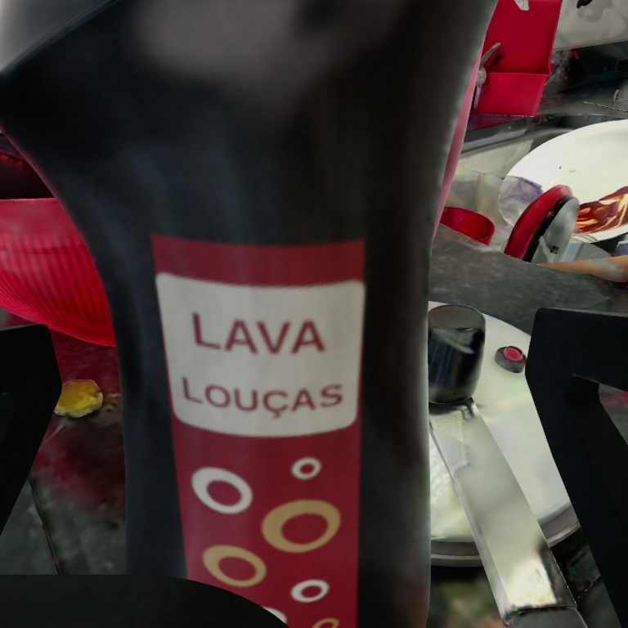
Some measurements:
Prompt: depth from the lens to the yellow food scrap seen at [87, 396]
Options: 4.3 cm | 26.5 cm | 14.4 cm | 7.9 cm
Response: 26.5 cm

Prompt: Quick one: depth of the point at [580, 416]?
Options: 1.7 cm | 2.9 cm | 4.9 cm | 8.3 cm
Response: 8.3 cm

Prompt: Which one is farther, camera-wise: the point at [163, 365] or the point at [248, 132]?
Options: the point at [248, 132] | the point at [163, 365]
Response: the point at [163, 365]

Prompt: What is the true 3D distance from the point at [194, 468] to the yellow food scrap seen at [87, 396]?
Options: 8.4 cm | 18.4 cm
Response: 18.4 cm

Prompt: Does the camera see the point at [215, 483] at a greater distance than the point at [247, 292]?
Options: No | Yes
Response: Yes

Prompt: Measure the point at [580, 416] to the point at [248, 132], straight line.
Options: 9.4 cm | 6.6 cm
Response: 6.6 cm

